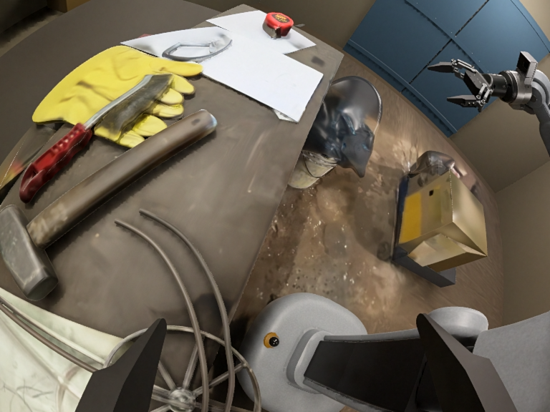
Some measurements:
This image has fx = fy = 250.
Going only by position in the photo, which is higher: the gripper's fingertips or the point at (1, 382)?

The gripper's fingertips.

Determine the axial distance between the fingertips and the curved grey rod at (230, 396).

0.7 in.

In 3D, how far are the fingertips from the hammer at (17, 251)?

10.2 in.

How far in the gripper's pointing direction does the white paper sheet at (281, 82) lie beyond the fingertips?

15.8 in.

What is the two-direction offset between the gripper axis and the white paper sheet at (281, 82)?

0.1 in to the right and 4.0 in up.

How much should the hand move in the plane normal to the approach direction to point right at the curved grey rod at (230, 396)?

2.0 in to the left and 6.4 in down.

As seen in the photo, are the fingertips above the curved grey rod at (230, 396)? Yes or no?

Yes.

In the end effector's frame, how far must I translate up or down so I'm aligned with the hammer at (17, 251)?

0.9 in down.

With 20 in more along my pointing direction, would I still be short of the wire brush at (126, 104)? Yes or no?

No.

